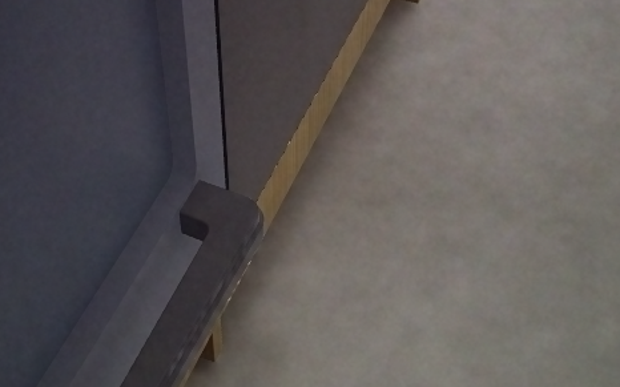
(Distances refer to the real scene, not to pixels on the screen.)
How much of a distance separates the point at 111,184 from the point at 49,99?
0.076 meters

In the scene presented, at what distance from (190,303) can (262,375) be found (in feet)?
0.698

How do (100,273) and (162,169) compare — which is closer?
(100,273)

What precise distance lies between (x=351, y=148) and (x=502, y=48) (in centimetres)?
16.3

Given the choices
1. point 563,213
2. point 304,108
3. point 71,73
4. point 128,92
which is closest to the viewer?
point 71,73

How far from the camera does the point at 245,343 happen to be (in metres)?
0.678

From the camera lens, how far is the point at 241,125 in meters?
0.546

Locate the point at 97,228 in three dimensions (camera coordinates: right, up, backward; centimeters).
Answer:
(-8.6, -1.4, -44.4)

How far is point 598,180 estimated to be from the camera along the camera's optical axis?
2.540ft

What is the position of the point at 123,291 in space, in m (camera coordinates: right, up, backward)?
(-0.078, -0.041, -0.461)

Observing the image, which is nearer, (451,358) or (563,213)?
(451,358)

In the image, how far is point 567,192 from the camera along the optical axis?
76.6 cm

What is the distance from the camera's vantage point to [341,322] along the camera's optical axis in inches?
27.17

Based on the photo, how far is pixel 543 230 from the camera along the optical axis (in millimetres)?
743

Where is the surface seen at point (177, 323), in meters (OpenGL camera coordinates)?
(-0.055, -0.054, -0.454)

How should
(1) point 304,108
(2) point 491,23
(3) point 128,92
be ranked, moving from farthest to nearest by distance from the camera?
(2) point 491,23 > (1) point 304,108 > (3) point 128,92

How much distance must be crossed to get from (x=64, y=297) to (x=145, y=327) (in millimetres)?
70

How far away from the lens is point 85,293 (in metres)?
0.451

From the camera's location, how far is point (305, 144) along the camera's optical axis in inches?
26.72

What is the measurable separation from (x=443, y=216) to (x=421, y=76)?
0.460ft

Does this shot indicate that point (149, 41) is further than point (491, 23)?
No

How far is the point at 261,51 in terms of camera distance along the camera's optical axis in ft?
1.782

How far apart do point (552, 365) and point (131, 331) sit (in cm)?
29.9
